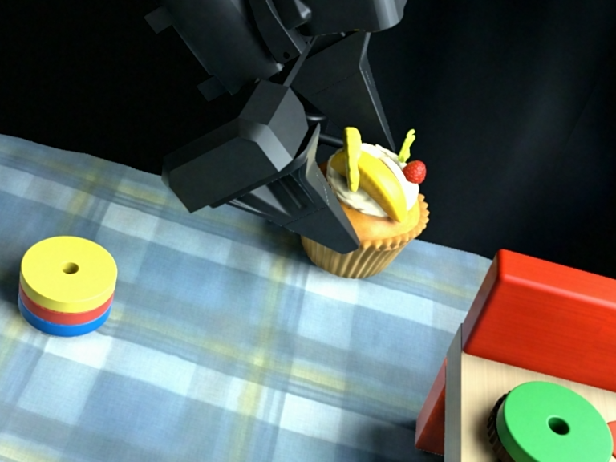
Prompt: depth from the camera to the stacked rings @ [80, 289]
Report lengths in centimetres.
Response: It's about 46.0cm away.

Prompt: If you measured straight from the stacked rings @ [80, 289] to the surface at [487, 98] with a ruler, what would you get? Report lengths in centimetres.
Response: ~49.6cm

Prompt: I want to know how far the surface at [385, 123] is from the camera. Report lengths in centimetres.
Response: I'd say 56.6cm.

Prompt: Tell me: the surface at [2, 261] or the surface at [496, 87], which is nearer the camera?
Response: Should be the surface at [2, 261].

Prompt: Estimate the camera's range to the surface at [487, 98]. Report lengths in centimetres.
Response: It's 86.4cm away.

